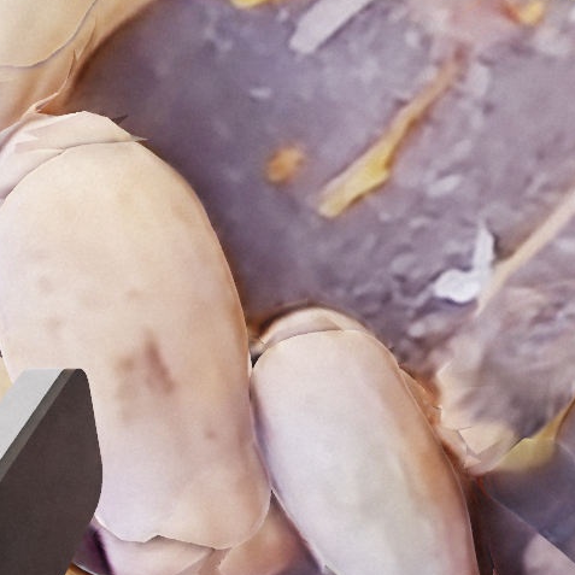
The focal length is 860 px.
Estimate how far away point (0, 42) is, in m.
0.549
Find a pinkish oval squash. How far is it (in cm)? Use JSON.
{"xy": [156, 288], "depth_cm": 52.4}
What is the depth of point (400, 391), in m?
0.582
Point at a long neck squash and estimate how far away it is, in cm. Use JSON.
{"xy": [415, 532], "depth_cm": 55.5}
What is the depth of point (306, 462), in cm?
55.5
